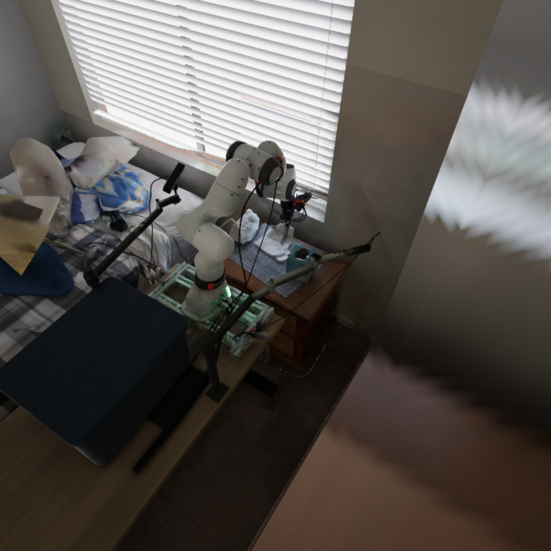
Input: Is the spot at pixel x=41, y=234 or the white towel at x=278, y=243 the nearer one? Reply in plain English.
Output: The spot at pixel x=41, y=234 is closest.
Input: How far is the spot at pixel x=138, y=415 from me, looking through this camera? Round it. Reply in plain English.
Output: It's roughly 1.3m from the lens.
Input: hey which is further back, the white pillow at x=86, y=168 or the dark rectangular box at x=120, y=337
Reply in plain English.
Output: The white pillow, I'd say.
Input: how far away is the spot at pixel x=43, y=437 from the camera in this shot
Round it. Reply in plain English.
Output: Somewhere near 1.3m.
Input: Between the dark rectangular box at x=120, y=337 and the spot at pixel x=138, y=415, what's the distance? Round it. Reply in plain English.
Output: Just about 0.3m.
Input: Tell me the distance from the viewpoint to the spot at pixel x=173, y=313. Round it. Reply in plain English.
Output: The spot at pixel x=173, y=313 sits about 1.4m away.
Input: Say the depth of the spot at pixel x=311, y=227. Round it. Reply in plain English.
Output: It's about 2.2m away.
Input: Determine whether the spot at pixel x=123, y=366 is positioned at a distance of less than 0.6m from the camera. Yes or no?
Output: no
